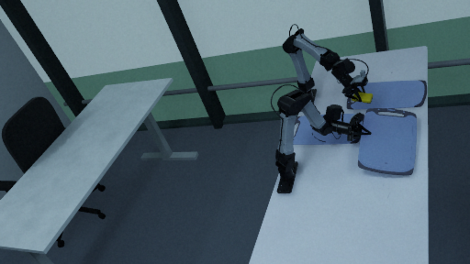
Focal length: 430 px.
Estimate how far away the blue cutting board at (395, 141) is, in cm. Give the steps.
Physical size ≈ 23.7 cm
Endpoints: (360, 138), (415, 144)
Size in the image = √((415 − 360)² + (144 − 138)²) = 55 px
Distance from the camera = focal length × physical size / size in the image = 430 × 23.7 / 55 = 185.3 cm
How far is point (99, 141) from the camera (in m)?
2.914
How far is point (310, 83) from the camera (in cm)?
238.2
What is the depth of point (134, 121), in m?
2.976
